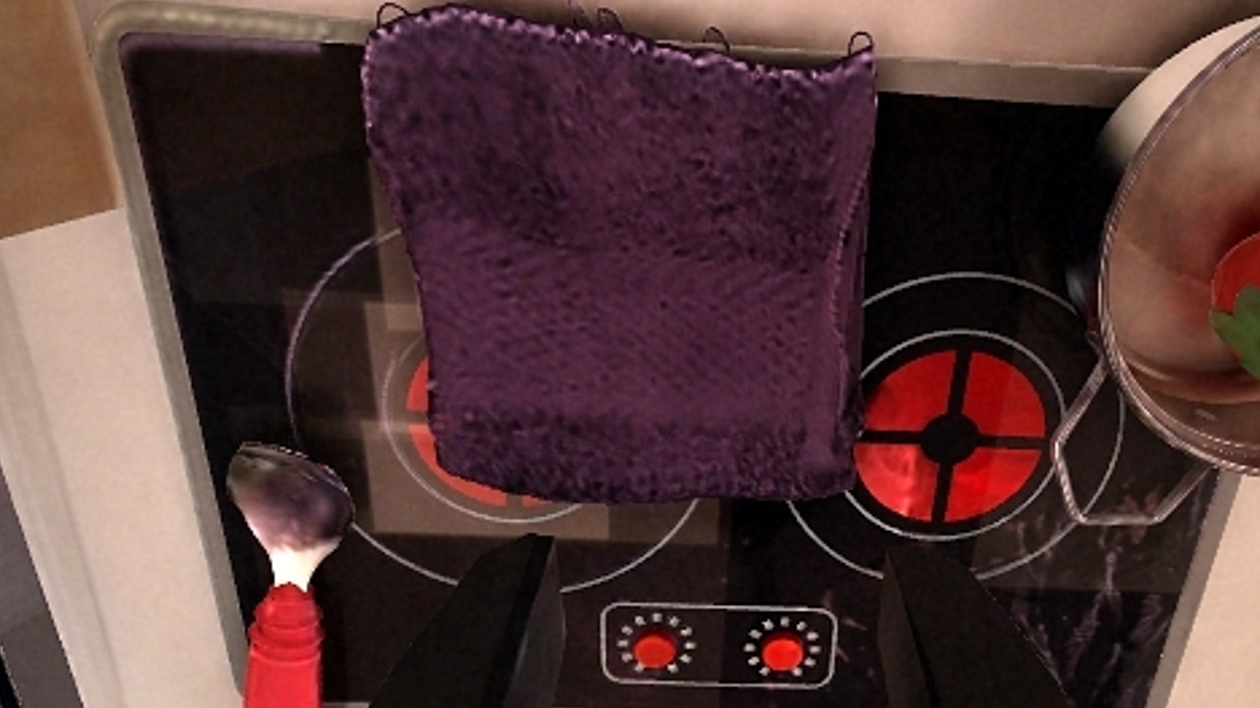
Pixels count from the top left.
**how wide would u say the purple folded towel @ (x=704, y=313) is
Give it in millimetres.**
~100 mm

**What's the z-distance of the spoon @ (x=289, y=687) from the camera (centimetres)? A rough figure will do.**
~20 cm

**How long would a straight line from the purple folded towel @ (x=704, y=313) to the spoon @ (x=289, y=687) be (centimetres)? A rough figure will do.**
~16 cm

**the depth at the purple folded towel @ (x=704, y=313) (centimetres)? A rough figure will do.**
~17 cm

